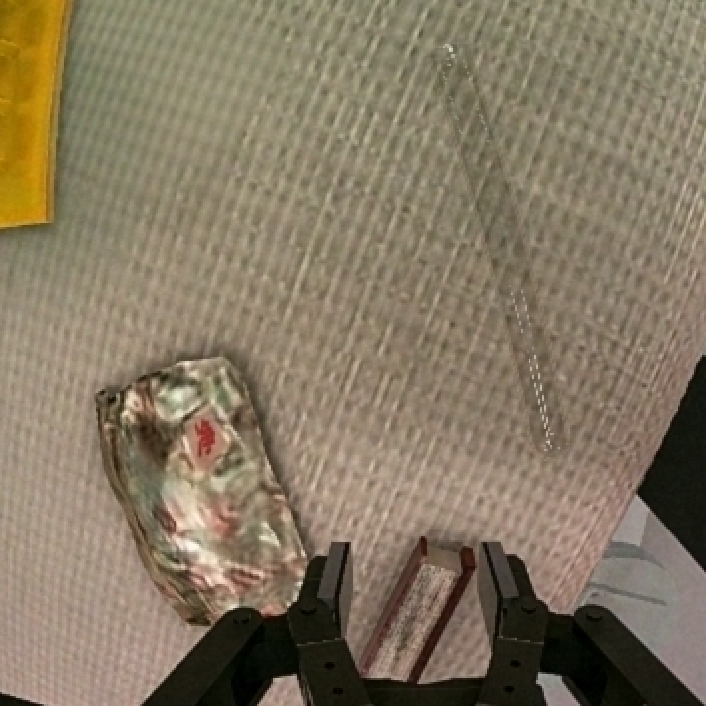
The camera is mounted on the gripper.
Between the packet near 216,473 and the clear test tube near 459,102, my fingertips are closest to the packet.
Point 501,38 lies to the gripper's right.
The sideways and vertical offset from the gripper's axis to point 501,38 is 4.2 cm right and 21.4 cm up.
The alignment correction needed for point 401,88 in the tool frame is 0.5 cm left and 18.6 cm up.
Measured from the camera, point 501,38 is 22.7 cm away.
